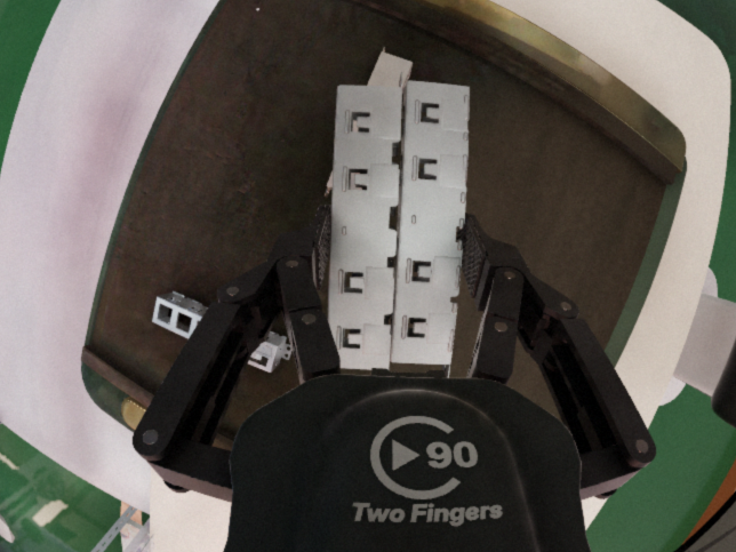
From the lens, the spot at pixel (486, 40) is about 285 millimeters away.
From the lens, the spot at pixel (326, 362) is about 90 millimeters away.
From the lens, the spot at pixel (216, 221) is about 328 millimeters away.
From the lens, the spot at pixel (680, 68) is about 318 millimeters away.
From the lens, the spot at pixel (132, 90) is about 428 millimeters away.
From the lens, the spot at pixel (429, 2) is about 288 millimeters away.
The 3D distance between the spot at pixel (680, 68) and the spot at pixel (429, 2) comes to 340 millimeters.
